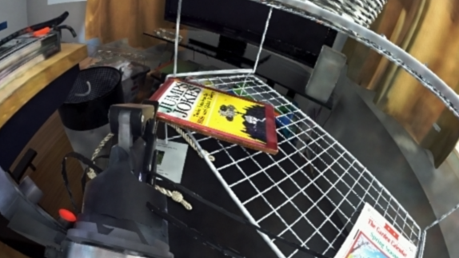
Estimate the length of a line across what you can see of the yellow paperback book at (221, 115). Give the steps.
Physical size ≈ 17.7 cm
Edge pixels: (152, 95), (275, 131)
Apparent size = sqrt((275 - 152)^2 + (131 - 95)^2) = 128 px
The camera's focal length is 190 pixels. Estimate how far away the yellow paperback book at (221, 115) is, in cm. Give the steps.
Depth = focal length * physical size / apparent size = 190 * 17.7 / 128 = 26.3 cm
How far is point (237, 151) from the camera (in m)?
0.53
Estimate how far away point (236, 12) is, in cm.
85.7
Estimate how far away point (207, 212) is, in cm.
36.2
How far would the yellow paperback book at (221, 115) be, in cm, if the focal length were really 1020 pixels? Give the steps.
Depth = focal length * physical size / apparent size = 1020 * 17.7 / 128 = 141.0 cm
